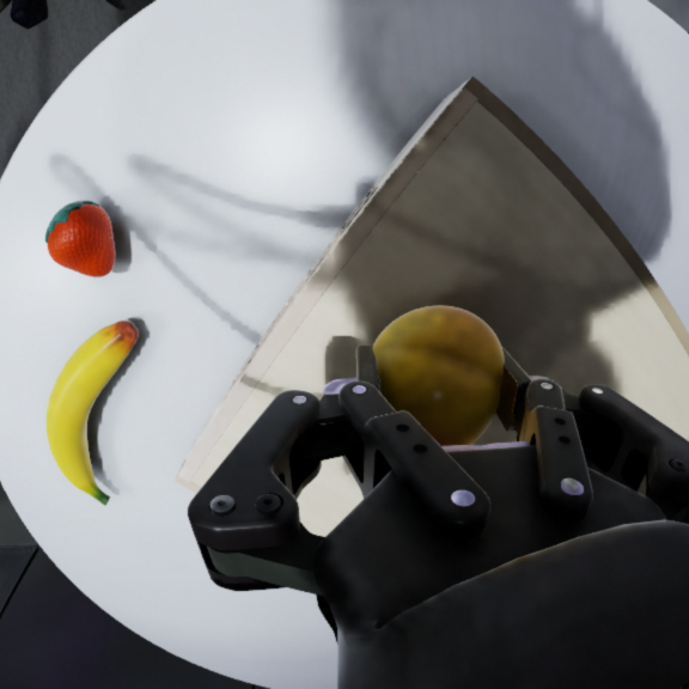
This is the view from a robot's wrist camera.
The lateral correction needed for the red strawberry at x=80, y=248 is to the left.
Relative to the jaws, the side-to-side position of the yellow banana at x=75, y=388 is 22 cm to the left.
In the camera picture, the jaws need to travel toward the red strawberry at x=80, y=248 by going up.
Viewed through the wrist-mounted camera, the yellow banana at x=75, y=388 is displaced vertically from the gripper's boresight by 4 cm down.
